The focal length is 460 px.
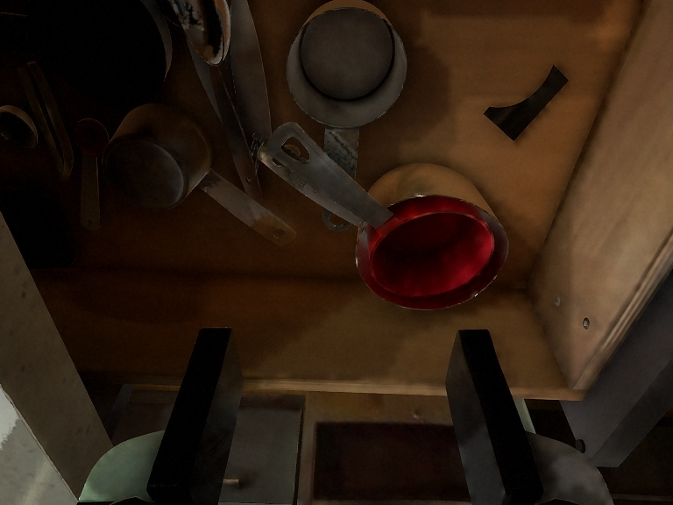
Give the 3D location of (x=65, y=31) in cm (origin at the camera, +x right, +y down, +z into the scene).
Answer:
(-13.6, -11.1, 23.1)

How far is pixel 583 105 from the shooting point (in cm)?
25.5

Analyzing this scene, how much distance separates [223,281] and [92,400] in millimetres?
111

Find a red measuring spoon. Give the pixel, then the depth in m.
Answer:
(95,132), 0.268 m

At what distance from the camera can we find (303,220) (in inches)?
12.04

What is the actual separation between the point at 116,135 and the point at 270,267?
5.34 inches

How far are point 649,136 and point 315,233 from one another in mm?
192

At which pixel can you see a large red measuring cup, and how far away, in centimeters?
(415, 233), 30.0 centimeters

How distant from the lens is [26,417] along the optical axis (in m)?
0.18

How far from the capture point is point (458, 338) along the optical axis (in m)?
0.10

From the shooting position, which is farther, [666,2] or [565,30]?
[565,30]

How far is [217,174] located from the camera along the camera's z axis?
0.28m

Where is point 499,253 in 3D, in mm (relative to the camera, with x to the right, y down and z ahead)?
(96, 1, 271)

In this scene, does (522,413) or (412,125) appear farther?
(522,413)

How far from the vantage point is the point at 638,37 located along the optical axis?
0.738 ft

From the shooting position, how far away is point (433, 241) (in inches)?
12.07

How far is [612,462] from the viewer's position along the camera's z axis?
0.27 meters

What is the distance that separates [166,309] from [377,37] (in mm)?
213

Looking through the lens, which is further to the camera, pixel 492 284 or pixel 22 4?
pixel 492 284

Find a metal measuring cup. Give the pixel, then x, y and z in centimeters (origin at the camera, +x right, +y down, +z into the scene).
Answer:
(167,161), at (-8.8, -4.7, 24.0)
